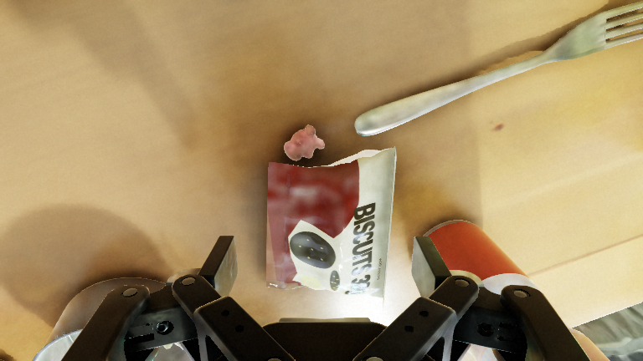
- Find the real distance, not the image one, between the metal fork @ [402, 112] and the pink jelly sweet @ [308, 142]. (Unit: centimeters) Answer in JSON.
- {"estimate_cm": 5.4}
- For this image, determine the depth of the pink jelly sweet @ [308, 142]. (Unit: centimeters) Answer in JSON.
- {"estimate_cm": 20.3}
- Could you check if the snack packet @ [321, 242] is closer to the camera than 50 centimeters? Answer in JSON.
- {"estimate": true}
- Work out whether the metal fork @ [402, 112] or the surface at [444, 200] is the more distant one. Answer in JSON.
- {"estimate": "surface at [444, 200]"}
